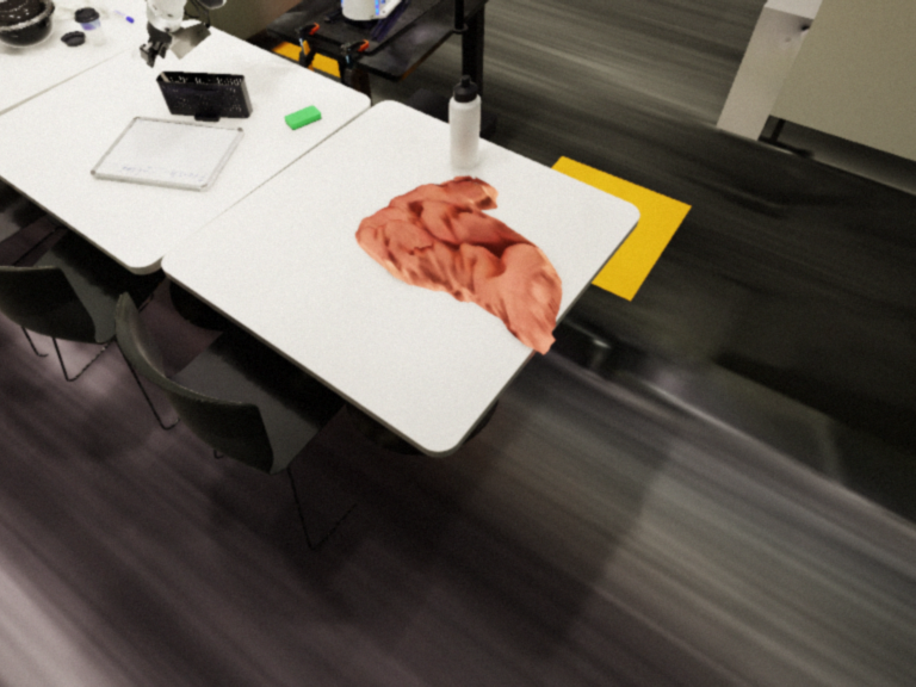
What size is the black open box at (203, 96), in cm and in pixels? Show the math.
Real size ~ 26.3 cm
Opposite edges: (162, 95), (250, 99)
Size in the image = sqrt((250 - 162)**2 + (99 - 95)**2) = 88 px
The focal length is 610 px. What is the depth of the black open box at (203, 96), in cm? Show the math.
Depth = focal length * real size / size in the image = 610 * 26.3 / 88 = 182.3 cm
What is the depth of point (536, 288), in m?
1.433
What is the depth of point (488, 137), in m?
2.912
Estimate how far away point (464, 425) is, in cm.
125.5
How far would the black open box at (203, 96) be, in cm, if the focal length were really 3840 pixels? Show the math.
Depth = focal length * real size / size in the image = 3840 * 26.3 / 88 = 1147.6 cm
